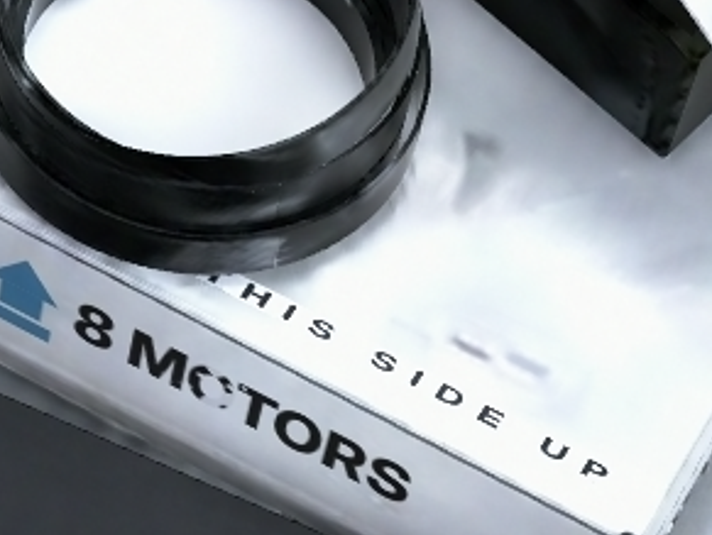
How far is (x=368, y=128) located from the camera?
1741 millimetres

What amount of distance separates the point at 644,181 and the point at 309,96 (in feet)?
0.510

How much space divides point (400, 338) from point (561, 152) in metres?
0.133

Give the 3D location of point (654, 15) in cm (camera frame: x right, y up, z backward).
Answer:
(13.1, 11.1, -179.2)

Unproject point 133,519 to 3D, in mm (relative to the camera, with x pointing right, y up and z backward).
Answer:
(-98, -111, -1791)

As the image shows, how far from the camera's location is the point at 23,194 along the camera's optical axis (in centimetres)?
176.3

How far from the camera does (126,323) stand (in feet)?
5.856

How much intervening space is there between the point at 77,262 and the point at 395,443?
0.523 feet

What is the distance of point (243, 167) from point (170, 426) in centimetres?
16.5

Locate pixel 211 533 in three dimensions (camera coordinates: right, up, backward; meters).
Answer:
(-0.064, -0.117, -1.793)

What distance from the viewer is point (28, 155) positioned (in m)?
1.759

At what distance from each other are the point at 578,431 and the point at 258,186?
0.570ft

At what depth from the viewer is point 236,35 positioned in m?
1.846

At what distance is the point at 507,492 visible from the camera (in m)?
1.740

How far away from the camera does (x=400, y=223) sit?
1.799m

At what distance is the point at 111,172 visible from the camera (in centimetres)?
172.7

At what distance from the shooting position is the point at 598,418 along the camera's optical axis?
69.08 inches

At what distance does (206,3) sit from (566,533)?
304 mm
